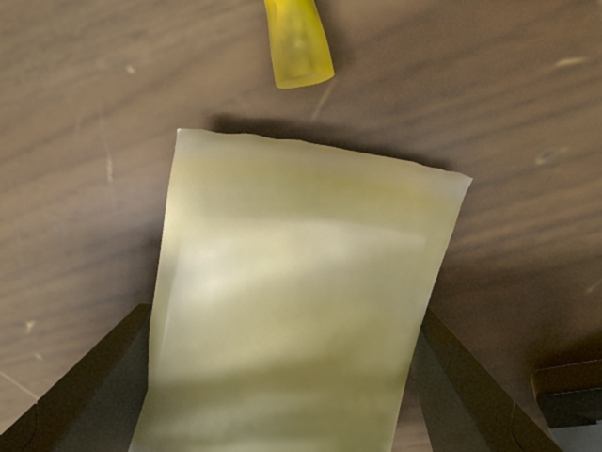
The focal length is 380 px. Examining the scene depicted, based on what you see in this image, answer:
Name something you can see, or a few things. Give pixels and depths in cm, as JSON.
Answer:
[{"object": "yellow banana", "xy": [302, 36], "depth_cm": 8.7}]

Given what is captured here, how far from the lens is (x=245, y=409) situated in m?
0.10

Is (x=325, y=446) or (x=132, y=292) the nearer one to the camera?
(x=325, y=446)

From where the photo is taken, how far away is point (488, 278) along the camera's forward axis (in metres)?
0.12

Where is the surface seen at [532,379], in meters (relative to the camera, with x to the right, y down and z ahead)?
(0.073, 0.048, 0.119)

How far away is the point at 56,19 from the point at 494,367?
0.554ft

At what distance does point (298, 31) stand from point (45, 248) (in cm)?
10.6

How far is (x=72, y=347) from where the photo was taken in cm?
13.6

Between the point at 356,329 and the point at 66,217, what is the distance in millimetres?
98

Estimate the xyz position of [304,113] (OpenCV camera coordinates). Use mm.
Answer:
(1, -32, 108)

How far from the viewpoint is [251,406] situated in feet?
0.34

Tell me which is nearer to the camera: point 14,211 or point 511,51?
point 511,51

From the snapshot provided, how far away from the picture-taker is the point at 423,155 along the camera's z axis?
0.356ft

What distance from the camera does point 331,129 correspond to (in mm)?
109

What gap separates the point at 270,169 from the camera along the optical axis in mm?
92

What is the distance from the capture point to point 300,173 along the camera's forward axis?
0.301 ft

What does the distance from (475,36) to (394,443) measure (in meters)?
0.13
